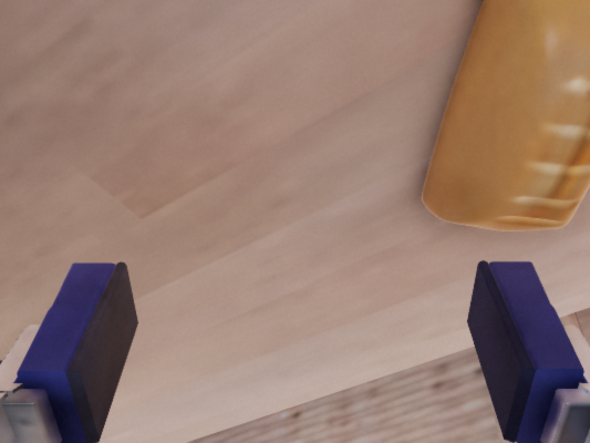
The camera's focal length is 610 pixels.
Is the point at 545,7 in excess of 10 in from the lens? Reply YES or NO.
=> NO.
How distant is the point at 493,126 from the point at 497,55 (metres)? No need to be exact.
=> Roughly 0.02 m.
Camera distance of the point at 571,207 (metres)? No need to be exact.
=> Roughly 0.19 m.
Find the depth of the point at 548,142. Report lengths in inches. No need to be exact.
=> Roughly 7 in.
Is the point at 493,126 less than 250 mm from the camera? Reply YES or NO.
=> YES.
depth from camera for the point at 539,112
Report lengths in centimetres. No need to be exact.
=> Roughly 16 cm.
